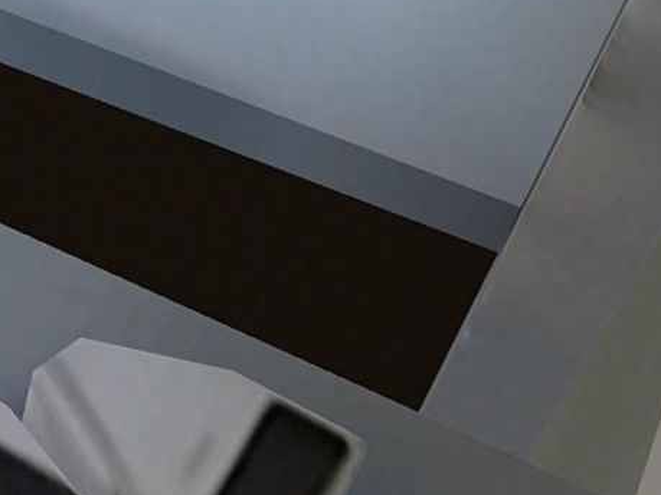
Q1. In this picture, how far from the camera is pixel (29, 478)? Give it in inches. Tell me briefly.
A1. I'd say 24.1 inches.

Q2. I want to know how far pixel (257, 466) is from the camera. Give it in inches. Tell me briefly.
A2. Close to 24.9 inches.

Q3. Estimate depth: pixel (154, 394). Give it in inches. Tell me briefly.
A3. I'd say 25.2 inches.

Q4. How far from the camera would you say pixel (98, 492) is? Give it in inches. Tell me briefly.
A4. It's 24.4 inches away.

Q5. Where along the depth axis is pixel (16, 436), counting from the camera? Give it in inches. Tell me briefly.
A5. I'd say 24.4 inches.

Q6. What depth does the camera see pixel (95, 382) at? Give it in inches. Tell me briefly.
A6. 25.1 inches, roughly.

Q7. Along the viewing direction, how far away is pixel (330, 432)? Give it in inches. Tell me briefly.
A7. It's 25.4 inches away.

